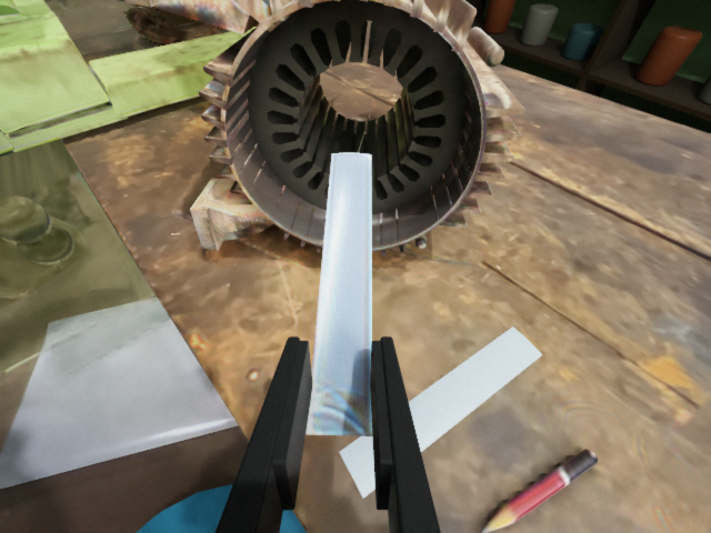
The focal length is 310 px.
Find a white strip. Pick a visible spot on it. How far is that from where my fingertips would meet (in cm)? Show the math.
Where the fingertips would meet: at (340, 362), depth ≈ 11.2 cm
White strip: at (342, 281), depth ≈ 13.7 cm
Forward = object depth - fingertip depth = 13.7 - 11.2 = 2.5 cm
Right of the fingertips ≈ 0.0 cm
Down from the fingertips ≈ -2.8 cm
Distance = sqrt(forward^2 + right^2 + down^2) = sqrt(2.5^2 + 0.0^2 + (-2.8)^2) = 3.8 cm
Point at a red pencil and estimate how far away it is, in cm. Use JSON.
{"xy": [570, 474], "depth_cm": 15.2}
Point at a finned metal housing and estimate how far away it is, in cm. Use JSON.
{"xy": [279, 114], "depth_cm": 20.1}
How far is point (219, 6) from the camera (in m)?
0.126
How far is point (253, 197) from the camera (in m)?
0.188
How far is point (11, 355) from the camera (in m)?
1.166
